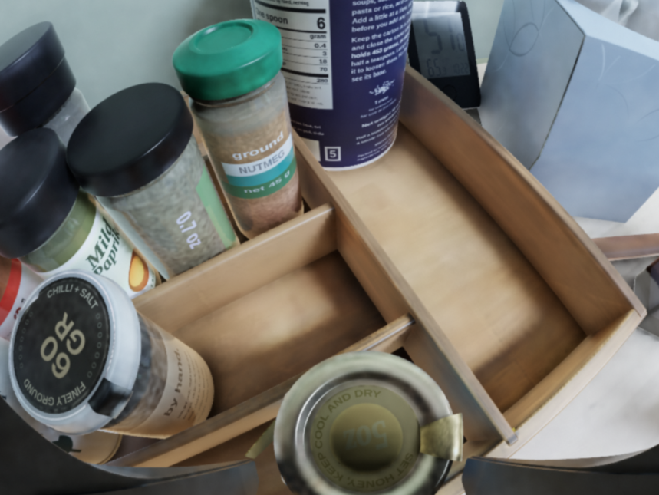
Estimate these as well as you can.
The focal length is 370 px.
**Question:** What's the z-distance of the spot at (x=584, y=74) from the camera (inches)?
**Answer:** 5.1 inches.

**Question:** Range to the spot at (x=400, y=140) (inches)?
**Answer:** 9.7 inches.

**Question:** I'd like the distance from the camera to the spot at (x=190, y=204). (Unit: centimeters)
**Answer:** 13.8 centimeters.

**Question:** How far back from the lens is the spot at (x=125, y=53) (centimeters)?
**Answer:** 19.7 centimeters.

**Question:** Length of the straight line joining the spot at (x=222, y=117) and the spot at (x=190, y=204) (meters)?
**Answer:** 0.036 meters.

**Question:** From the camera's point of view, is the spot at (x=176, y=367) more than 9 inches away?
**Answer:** No.

